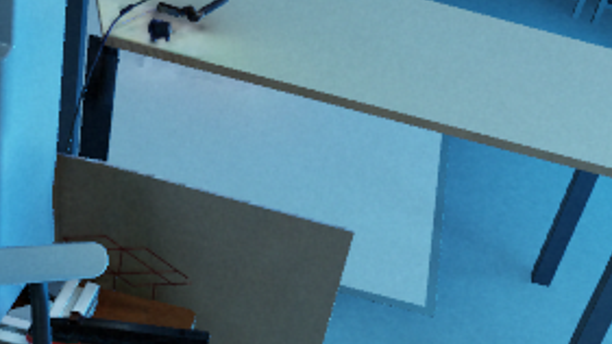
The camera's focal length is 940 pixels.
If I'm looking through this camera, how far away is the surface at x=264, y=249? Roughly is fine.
About 1.2 meters.
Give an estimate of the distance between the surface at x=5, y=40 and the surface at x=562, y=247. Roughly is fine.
About 2.0 meters.
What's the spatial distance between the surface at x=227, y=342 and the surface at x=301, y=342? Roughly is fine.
About 0.1 meters.
